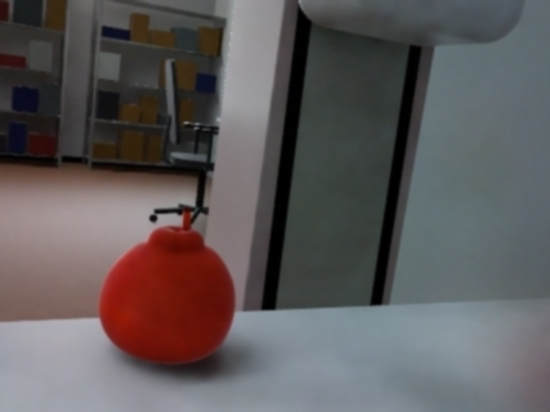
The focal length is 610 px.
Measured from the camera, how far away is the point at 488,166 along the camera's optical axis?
169.7cm

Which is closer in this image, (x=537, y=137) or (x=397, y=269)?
(x=537, y=137)

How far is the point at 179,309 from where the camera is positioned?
0.347 meters

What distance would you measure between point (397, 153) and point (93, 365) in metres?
0.544

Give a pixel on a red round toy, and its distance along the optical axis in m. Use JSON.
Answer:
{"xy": [171, 309], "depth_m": 0.346}

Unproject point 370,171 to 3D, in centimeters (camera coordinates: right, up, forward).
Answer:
(12.4, 4.4, 79.0)

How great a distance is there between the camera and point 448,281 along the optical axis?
5.977 feet

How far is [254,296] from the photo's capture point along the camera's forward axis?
0.752 meters

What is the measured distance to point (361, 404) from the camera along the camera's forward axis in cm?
34.7

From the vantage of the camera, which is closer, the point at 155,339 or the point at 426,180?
the point at 155,339

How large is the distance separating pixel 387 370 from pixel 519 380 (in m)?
0.093

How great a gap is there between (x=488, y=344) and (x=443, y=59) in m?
1.558

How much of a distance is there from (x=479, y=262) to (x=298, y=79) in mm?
1180

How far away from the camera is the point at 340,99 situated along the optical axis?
29.46 inches

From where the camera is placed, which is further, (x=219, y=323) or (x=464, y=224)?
(x=464, y=224)

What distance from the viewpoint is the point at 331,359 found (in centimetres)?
40.6

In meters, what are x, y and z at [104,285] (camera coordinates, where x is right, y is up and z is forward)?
(-0.104, -0.048, 0.373)

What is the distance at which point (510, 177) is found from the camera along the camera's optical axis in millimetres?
1625
